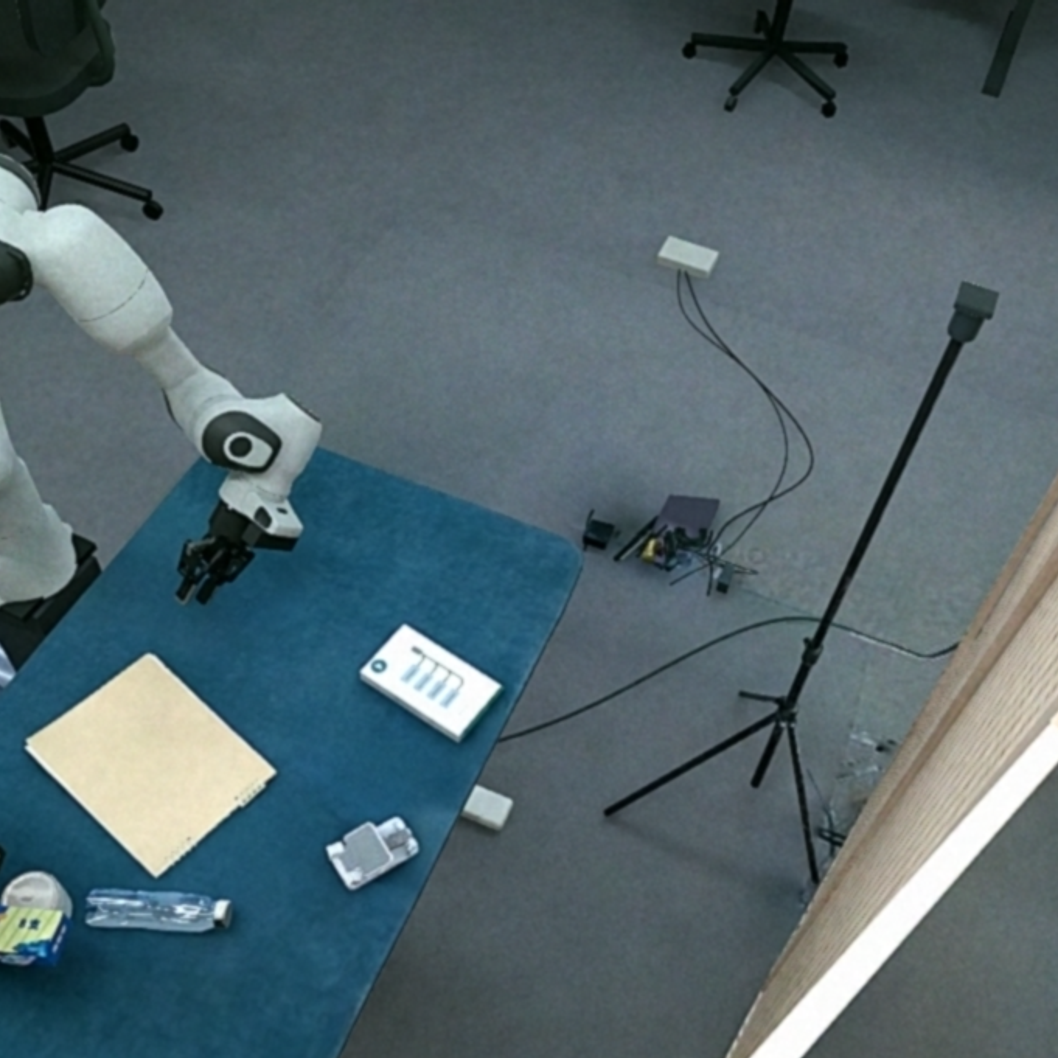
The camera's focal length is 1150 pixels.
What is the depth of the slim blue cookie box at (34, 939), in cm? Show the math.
Actual span ≈ 6.4 cm
Edges: (34, 909), (34, 964)
Span in the image = 964 - 909 = 55 px
Distance from the camera = focal length * actual span / span in the image = 1150 * 6.4 / 55 = 133.8 cm
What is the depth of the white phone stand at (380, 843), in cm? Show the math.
Actual span ≈ 11.1 cm
Edges: (337, 869), (408, 828)
Span in the image = sqrt((408 - 337)^2 + (869 - 828)^2) = 82 px
Distance from the camera = focal length * actual span / span in the image = 1150 * 11.1 / 82 = 155.7 cm
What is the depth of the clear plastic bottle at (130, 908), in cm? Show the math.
Actual span ≈ 16.3 cm
Edges: (85, 906), (214, 913)
Span in the image = sqrt((214 - 85)^2 + (913 - 906)^2) = 129 px
Distance from the camera = focal length * actual span / span in the image = 1150 * 16.3 / 129 = 145.3 cm
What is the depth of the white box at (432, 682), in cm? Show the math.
Actual span ≈ 19.4 cm
Edges: (380, 649), (481, 714)
Span in the image = sqrt((481 - 380)^2 + (714 - 649)^2) = 120 px
Distance from the camera = focal length * actual span / span in the image = 1150 * 19.4 / 120 = 185.9 cm
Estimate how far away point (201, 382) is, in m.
1.64
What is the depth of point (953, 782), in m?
1.10
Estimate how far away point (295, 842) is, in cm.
162.2
